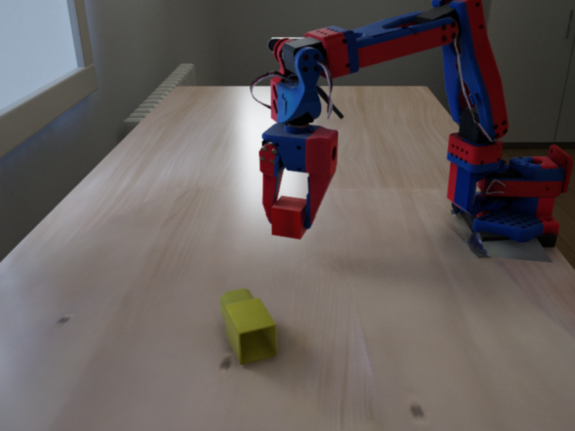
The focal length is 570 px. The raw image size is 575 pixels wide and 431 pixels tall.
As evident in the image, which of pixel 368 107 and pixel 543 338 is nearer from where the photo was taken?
pixel 543 338

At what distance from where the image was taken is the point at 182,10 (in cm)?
231.6

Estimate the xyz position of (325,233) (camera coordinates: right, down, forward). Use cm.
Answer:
(4.3, 2.0, 64.5)

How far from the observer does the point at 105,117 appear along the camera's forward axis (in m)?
1.38

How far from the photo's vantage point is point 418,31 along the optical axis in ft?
1.64

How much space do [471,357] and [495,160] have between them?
0.753 feet

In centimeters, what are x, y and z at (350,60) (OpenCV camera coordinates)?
(5.4, -13.3, 48.8)

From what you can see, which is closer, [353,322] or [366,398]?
[366,398]

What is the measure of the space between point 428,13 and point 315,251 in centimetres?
26.0

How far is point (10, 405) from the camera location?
405 millimetres

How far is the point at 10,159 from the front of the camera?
921mm

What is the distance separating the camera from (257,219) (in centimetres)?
67.9

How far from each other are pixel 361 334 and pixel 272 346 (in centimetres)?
7.8

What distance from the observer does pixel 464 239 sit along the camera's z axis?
2.056 ft

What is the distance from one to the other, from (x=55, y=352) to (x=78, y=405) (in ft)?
0.23

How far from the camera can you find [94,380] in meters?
0.43

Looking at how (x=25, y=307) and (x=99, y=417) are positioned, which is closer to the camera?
(x=99, y=417)
